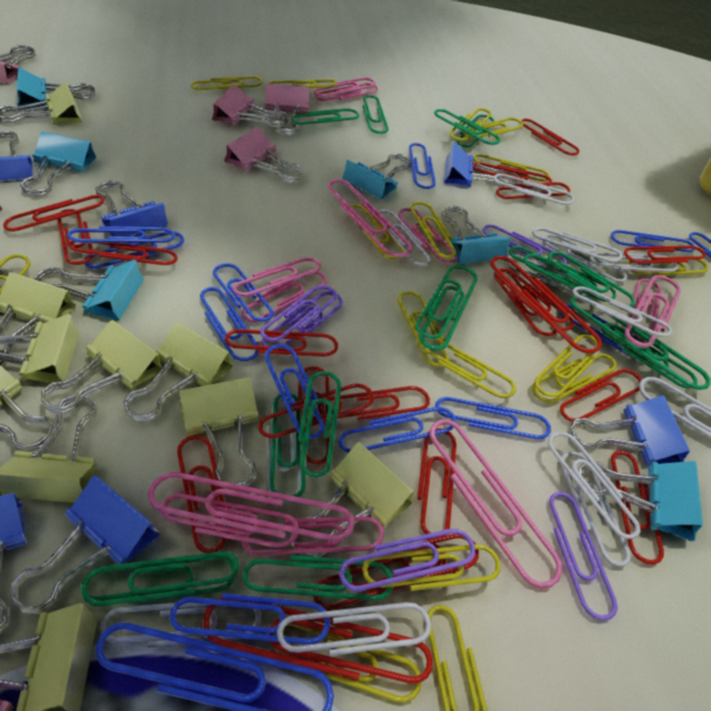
Query: What depth does the camera see the blue binder clip at (462,160) at?
[A] 27.3 centimetres [B] 15.0 centimetres
Result: A
Query: Estimate the camera's range to the pink paper clip at (368,208).
[A] 68.5 centimetres [B] 24.5 centimetres [C] 40.9 centimetres
Result: B
Query: What's nearer the camera in this picture, the yellow paper clip at (442,363) or the blue paper clip at (202,687)?
[A] the blue paper clip [B] the yellow paper clip
Result: A
Query: Give me the range from the camera to the pink binder clip at (9,76).
[A] 4.0 centimetres [B] 14.8 centimetres [C] 28.7 centimetres [D] 7.7 centimetres
Result: C
Query: quick q: the yellow-green binder clip at (65,103) farther from cam than the green paper clip at (336,400)?
[A] No [B] Yes
Result: B
Query: Which is at a greater distance from the camera, the spot at (276,671) or the spot at (631,330)?
[A] the spot at (276,671) [B] the spot at (631,330)
Result: B
